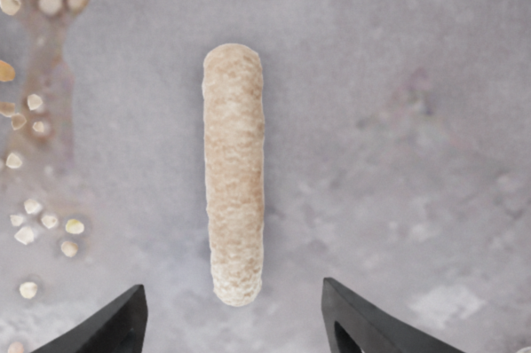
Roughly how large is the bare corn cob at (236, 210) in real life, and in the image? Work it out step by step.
True size ≈ 10.7 cm
Edge pixels: (231, 43), (239, 305)
Apparent size = √((239 − 231)² + (305 − 43)²) = 262 px
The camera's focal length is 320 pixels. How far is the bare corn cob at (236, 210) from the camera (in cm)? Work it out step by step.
Depth = focal length × true size / apparent size = 320 × 10.7 / 262 = 13.1 cm
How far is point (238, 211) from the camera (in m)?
0.129
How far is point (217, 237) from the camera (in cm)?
13.4
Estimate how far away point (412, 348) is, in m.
0.065
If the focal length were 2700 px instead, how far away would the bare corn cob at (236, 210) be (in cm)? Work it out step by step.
Depth = focal length × true size / apparent size = 2700 × 10.7 / 262 = 110.3 cm
